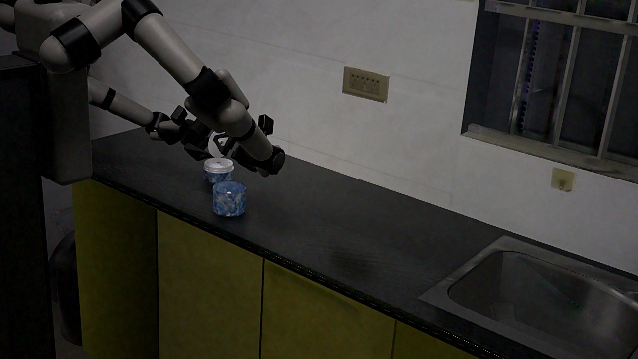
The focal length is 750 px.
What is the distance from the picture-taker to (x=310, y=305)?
1.823m

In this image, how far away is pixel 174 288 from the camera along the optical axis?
7.108 feet

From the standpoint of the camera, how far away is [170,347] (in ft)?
7.410

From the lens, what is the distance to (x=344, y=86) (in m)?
2.218

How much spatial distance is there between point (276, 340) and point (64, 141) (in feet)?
2.401

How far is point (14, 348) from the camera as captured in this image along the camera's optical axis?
179.3 centimetres

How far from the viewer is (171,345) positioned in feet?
7.390

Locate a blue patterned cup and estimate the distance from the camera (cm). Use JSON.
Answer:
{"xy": [232, 201], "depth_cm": 195.4}

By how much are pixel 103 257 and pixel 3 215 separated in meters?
0.717

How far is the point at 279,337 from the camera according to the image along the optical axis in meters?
1.927

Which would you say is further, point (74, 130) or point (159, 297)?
point (159, 297)

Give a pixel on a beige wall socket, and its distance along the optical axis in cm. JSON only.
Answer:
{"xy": [375, 86], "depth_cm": 214.9}

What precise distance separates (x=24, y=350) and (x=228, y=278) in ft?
1.745

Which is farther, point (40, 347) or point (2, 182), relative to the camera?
point (40, 347)

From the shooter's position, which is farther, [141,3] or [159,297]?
[159,297]

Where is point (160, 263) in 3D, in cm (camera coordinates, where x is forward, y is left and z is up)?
(217.8, 46.2, -24.6)

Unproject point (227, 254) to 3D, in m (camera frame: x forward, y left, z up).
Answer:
(1.977, 0.242, -0.200)

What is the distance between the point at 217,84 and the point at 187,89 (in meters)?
0.063

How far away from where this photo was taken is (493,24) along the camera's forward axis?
1.998 m
